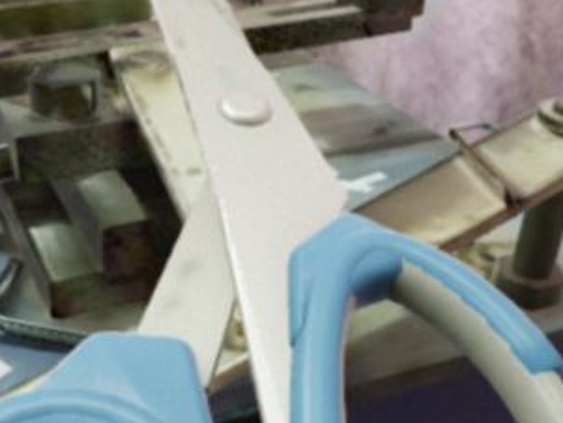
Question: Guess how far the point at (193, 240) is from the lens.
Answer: Around 11.3 centimeters.

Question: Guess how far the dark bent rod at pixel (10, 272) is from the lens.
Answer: Around 23.7 centimeters.

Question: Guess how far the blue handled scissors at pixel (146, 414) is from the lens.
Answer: Around 8.7 centimeters.

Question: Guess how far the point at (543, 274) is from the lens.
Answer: Around 25.0 centimeters.

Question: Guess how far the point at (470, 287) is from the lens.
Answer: Around 11.0 centimeters.

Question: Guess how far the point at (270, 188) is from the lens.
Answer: Around 12.0 centimeters.

